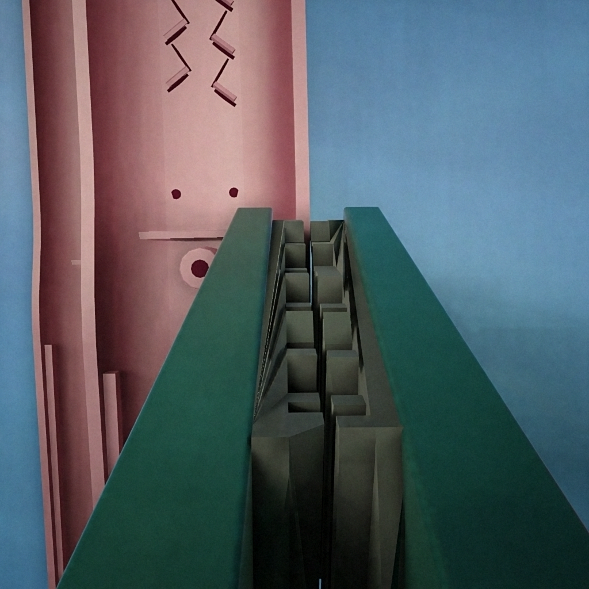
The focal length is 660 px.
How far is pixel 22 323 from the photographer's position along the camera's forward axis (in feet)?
0.510

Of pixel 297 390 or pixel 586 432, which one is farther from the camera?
pixel 586 432

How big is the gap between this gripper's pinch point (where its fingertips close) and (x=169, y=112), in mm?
34

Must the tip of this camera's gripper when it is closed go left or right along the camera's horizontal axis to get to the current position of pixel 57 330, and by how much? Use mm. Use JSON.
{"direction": "left", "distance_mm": 53}

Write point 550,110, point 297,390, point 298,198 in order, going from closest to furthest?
1. point 297,390
2. point 298,198
3. point 550,110

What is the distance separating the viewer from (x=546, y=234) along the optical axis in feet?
0.444

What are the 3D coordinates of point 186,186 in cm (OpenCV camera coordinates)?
(-1.5, -1.5, 9.1)

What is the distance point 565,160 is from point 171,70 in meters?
0.084

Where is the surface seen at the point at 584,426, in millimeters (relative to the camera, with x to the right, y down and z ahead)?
(60, 27, 136)

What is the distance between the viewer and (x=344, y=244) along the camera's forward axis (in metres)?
0.067

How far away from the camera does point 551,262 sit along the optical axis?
136mm

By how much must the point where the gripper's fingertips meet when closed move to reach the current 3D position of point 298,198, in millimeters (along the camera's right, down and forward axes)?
(-1, -14, 3)

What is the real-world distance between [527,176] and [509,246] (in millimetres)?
15

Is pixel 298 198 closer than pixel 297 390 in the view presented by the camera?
No

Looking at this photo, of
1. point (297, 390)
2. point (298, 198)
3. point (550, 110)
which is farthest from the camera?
point (550, 110)

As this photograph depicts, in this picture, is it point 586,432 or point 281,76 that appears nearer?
point 281,76

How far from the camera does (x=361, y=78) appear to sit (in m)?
0.140

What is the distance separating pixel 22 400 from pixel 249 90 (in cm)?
10.3

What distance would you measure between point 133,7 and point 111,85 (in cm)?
1.1

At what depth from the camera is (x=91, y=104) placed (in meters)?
0.084

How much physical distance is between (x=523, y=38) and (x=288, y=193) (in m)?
0.077

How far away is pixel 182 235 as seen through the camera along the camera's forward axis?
8.9cm

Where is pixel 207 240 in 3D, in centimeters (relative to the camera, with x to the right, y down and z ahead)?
(-1.2, -0.7, 9.1)

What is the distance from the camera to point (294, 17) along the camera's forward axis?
0.081 metres

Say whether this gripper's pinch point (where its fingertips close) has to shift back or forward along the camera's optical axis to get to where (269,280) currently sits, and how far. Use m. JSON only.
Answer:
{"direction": "back", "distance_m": 0.022}

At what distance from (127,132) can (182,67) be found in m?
0.012

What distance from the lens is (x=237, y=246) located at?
0.063 meters
